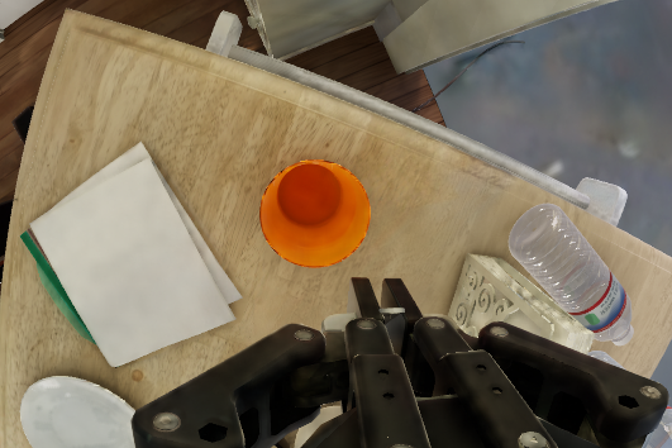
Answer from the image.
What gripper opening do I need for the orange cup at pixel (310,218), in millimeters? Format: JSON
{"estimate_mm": 77}

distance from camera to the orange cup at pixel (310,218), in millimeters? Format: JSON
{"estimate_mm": 395}

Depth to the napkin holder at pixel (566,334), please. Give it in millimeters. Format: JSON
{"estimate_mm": 259}

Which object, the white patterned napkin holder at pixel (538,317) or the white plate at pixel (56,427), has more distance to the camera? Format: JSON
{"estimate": "white plate"}

